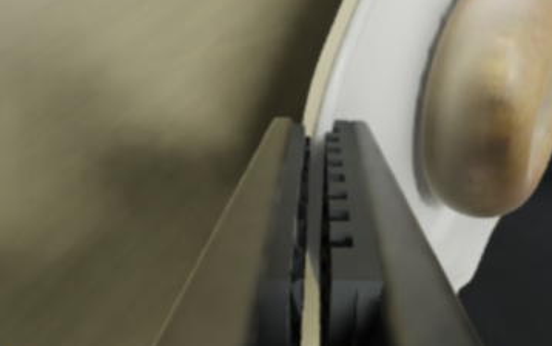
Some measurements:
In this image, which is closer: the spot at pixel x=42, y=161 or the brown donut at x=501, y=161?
The brown donut at x=501, y=161.

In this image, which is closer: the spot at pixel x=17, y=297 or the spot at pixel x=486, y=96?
The spot at pixel x=486, y=96.

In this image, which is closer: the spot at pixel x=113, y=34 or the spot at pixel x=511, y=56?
The spot at pixel x=511, y=56.

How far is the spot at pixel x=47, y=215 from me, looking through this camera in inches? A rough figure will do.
5 inches.

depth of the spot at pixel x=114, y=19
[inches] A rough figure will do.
4 inches.

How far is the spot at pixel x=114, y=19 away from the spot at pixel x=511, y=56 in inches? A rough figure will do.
4 inches.

